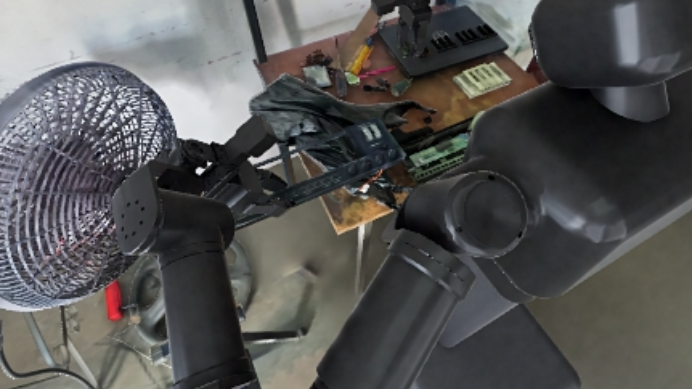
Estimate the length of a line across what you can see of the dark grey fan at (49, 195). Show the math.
Actual size ≈ 45.5 cm
Endpoints: (13, 309), (93, 61)
Size in pixels = √((93 - 13)² + (309 - 61)²) = 261 px
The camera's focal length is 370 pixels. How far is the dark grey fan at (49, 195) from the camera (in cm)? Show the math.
Distance from the camera = focal length × actual size / size in pixels = 370 × 45.5 / 261 = 64.5 cm
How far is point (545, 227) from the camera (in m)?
0.39
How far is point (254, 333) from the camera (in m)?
1.08
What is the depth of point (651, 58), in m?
0.33
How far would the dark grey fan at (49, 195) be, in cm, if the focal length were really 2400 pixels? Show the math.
Distance from the camera = focal length × actual size / size in pixels = 2400 × 45.5 / 261 = 418.4 cm
